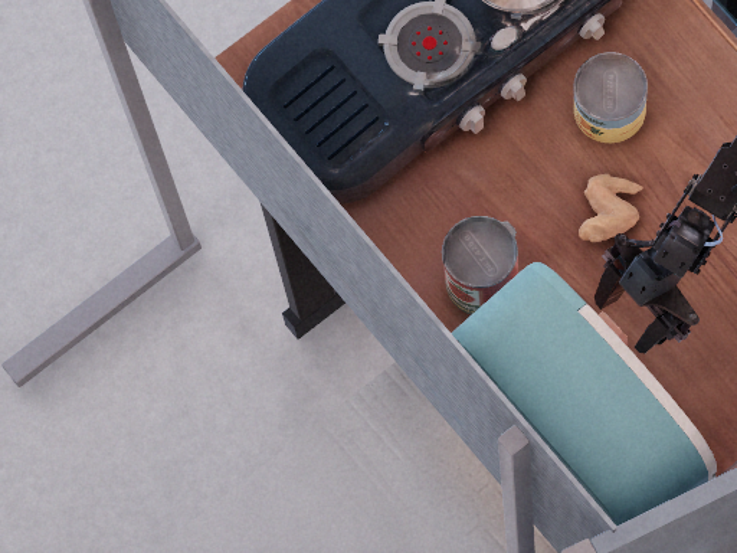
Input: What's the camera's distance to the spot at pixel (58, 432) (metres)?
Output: 3.33 metres.
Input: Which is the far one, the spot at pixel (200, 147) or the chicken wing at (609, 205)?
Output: The spot at pixel (200, 147).
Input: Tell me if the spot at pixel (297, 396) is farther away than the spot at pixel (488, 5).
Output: Yes.
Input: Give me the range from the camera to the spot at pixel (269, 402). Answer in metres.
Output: 3.33 metres.
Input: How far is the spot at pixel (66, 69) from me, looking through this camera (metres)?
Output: 3.48 metres.
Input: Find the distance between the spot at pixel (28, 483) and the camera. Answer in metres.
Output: 3.32 metres.
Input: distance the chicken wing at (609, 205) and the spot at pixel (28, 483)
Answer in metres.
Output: 0.94 metres.
